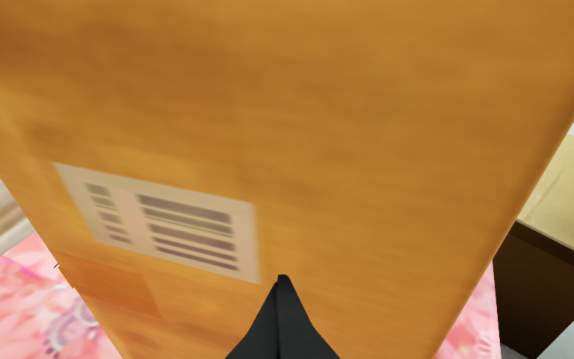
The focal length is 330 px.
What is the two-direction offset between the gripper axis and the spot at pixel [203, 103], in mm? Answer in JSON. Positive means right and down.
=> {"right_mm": -25, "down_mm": -58}
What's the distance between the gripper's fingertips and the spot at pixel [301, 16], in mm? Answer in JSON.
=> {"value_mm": 83}
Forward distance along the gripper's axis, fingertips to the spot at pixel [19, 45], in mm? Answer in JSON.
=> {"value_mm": 39}
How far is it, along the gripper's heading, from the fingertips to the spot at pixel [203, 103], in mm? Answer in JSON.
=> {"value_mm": 23}
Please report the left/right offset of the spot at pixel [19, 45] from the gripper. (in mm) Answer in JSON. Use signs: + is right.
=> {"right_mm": -91}
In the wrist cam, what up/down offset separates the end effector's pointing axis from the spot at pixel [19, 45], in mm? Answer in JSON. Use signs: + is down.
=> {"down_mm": -74}
